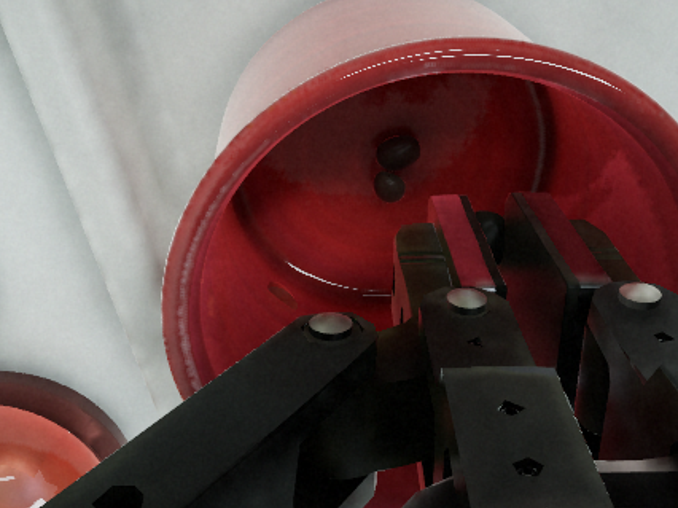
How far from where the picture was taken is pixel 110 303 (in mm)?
242

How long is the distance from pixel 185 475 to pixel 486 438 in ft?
0.098

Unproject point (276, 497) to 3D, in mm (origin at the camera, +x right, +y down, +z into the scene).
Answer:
(-7, 27, 105)

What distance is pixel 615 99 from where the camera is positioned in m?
0.136

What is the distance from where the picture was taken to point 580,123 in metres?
0.195

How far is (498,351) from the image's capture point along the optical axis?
4.47 inches

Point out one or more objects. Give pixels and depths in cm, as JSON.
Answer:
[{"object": "coffee bean", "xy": [409, 152], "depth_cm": 21.6}]

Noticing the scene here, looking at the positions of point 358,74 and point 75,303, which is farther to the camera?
point 75,303

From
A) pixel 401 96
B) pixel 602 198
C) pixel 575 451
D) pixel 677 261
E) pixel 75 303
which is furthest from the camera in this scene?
pixel 75 303

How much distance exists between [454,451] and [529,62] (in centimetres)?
6.4

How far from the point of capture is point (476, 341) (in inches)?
4.59

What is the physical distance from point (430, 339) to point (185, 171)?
11.9cm

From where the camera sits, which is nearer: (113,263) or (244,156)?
(244,156)

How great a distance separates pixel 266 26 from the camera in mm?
208

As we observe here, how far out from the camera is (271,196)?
22.4 centimetres

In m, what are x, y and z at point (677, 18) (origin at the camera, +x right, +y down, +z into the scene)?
(0.075, -0.052, 0.214)

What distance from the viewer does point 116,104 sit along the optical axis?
0.656 feet

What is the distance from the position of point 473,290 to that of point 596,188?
0.083 meters
